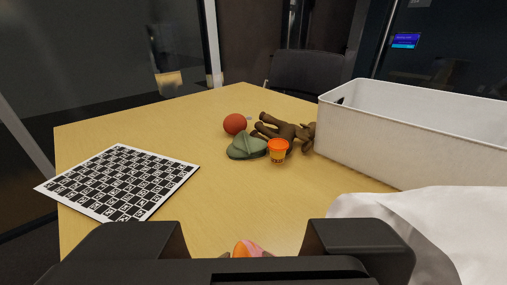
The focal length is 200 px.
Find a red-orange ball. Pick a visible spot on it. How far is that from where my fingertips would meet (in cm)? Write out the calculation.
Where the fingertips would meet: at (244, 256), depth ~ 14.3 cm
Red-orange ball: at (234, 127), depth ~ 62.6 cm
Forward = object depth - fingertip depth = 62.6 - 14.3 = 48.3 cm
Right of the fingertips ~ -5.5 cm
Down from the fingertips ~ -13.1 cm
Straight-line distance = sqrt(forward**2 + right**2 + down**2) = sqrt(48.3**2 + (-5.5)**2 + (-13.1)**2) = 50.3 cm
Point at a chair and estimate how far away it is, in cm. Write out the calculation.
Position in the image: (287, 72)
Edges: (270, 65), (341, 77)
Size in pixels = sqrt((341 - 270)**2 + (77 - 65)**2) = 72 px
True size ~ 47.9 cm
Distance = focal length * true size / size in pixels = 200 * 47.9 / 72 = 133.1 cm
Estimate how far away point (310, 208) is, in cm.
40.4
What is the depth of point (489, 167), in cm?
31.7
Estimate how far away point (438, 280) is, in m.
0.221
